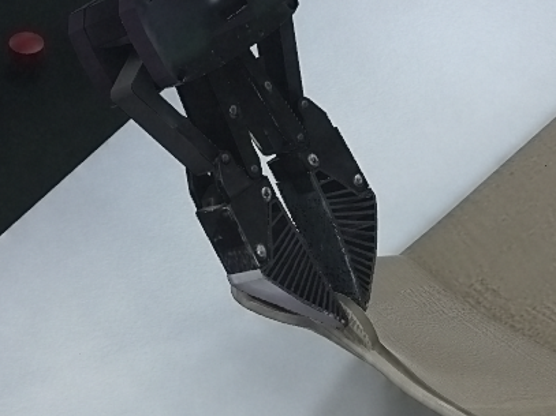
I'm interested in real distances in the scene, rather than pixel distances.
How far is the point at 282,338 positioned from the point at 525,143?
18.7 cm

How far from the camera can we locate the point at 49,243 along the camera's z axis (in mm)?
1679

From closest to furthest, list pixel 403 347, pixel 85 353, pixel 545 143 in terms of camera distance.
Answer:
pixel 403 347 < pixel 85 353 < pixel 545 143

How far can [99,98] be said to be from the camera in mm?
2478

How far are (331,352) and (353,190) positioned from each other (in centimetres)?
19.5

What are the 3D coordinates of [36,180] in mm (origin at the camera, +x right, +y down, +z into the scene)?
(-173, -20, 2405)

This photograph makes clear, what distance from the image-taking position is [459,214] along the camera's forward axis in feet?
5.53

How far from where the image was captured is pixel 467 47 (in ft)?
5.96

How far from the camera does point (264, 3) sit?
142.5 centimetres

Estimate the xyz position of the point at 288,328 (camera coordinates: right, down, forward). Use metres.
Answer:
(0.005, 0.059, 1.643)

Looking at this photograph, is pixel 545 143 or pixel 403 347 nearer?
pixel 403 347

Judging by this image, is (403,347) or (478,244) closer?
(403,347)

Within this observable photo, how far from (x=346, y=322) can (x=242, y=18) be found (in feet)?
0.46

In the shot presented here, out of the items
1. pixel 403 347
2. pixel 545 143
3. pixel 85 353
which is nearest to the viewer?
pixel 403 347

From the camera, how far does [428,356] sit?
150.9cm

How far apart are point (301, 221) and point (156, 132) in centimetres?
8.3

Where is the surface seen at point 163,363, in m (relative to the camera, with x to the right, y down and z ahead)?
(-0.055, 0.075, 1.619)

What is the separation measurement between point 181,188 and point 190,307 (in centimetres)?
8.9

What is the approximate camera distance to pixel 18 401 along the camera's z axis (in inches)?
62.74

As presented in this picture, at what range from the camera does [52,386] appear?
1.60m

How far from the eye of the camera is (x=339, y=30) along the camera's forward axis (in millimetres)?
1821

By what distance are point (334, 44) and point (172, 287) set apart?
0.21m
